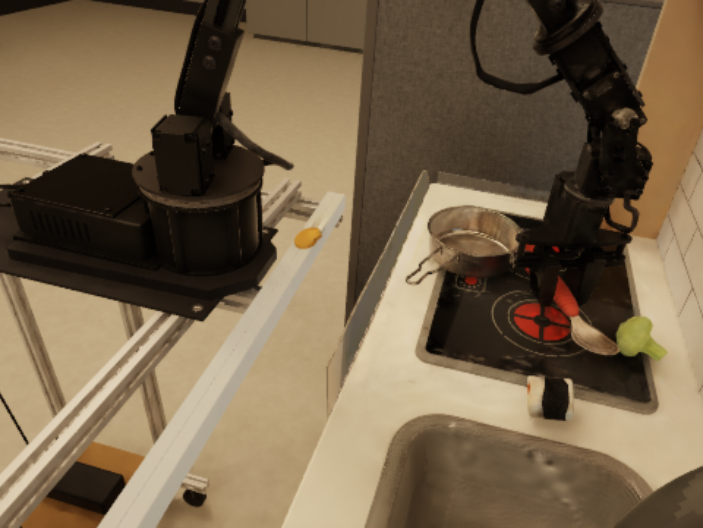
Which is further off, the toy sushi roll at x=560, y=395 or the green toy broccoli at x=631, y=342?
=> the green toy broccoli
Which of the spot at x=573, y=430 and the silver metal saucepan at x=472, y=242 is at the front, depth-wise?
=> the spot at x=573, y=430
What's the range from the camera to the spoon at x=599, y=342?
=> 0.442 meters
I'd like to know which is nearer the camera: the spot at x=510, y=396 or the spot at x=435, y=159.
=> the spot at x=510, y=396
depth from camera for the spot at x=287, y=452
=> 1.178 meters
